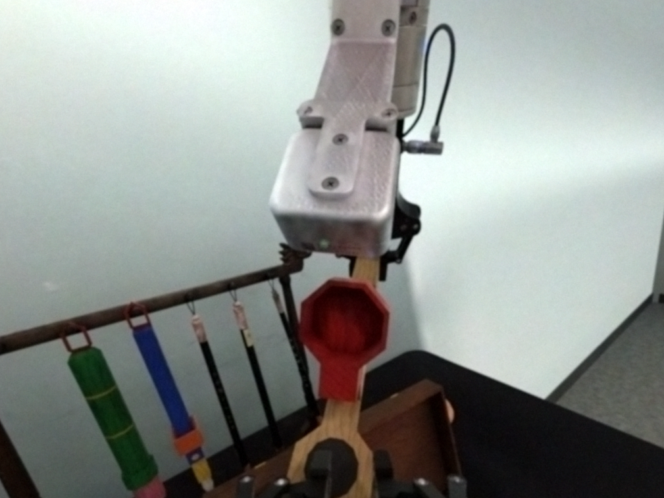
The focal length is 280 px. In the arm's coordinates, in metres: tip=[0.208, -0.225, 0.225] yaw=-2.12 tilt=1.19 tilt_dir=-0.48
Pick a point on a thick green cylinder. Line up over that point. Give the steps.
Thick green cylinder: pixel (96, 376)
Spot straight below the gripper: below the image
Gap right in the image ~ -0.207 m
Gap up in the image ~ 0.090 m
Image right, in the arm's axes = (cos(yaw), sin(yaw)) = (cos(-2.12), sin(-2.12)) = (-0.522, -0.853)
Image up, in the arm's axes = (-sin(yaw), cos(yaw)) = (0.853, -0.522)
Move = gap right * image right + gap up * image up = -0.207 * (-0.522, -0.853) + 0.090 * (0.853, -0.522) = (0.185, 0.130) m
Target = tip + move = (0.208, -0.225) + (0.185, 0.130) = (0.393, -0.095) m
Length of the move = sqrt(0.185**2 + 0.130**2) = 0.226 m
Lined up already (within 0.02 m)? 0.226 >= 0.02, so no
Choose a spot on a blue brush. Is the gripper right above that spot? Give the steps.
Blue brush: pixel (179, 422)
Spot straight below the gripper: below the image
Gap right in the image ~ -0.178 m
Gap up in the image ~ 0.116 m
Image right, in the arm's axes = (cos(yaw), sin(yaw)) = (cos(-2.12), sin(-2.12)) = (-0.522, -0.853)
Image up, in the arm's axes = (-sin(yaw), cos(yaw)) = (0.853, -0.522)
Move = gap right * image right + gap up * image up = -0.178 * (-0.522, -0.853) + 0.116 * (0.853, -0.522) = (0.192, 0.091) m
Target = tip + move = (0.208, -0.225) + (0.192, 0.091) = (0.400, -0.134) m
Length of the move = sqrt(0.192**2 + 0.091**2) = 0.212 m
Lined up (within 0.02 m)? 0.212 >= 0.02, so no
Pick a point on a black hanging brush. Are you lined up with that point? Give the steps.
Black hanging brush: pixel (268, 413)
Spot straight below the gripper: below the image
Gap right in the image ~ -0.115 m
Gap up in the image ~ 0.165 m
Image right, in the arm's axes = (cos(yaw), sin(yaw)) = (cos(-2.12), sin(-2.12)) = (-0.522, -0.853)
Image up, in the arm's axes = (-sin(yaw), cos(yaw)) = (0.853, -0.522)
Move = gap right * image right + gap up * image up = -0.115 * (-0.522, -0.853) + 0.165 * (0.853, -0.522) = (0.201, 0.012) m
Target = tip + move = (0.208, -0.225) + (0.201, 0.012) = (0.409, -0.213) m
Length of the move = sqrt(0.201**2 + 0.012**2) = 0.201 m
Lined up (within 0.02 m)? 0.201 >= 0.02, so no
